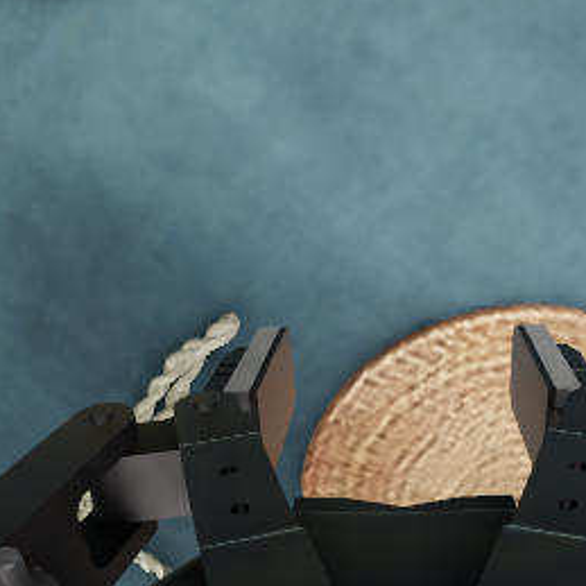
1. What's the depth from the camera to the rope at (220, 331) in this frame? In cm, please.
22.1 cm
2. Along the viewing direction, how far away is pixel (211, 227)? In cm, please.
21.8 cm
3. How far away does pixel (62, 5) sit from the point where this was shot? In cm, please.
20.2 cm
